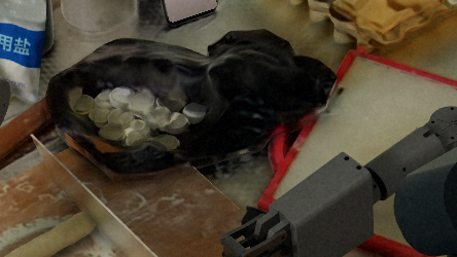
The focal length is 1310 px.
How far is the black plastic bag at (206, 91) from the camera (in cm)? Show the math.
Physical size ~ 32.0 cm
Opposite edges: (56, 128), (323, 63)
Apparent size = sqrt((323 - 56)**2 + (128 - 63)**2) = 275 px
Distance from the camera = focal length * physical size / apparent size = 1310 * 32.0 / 275 = 152.4 cm
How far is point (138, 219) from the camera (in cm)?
143.7
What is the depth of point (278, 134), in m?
1.53
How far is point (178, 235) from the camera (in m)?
1.42
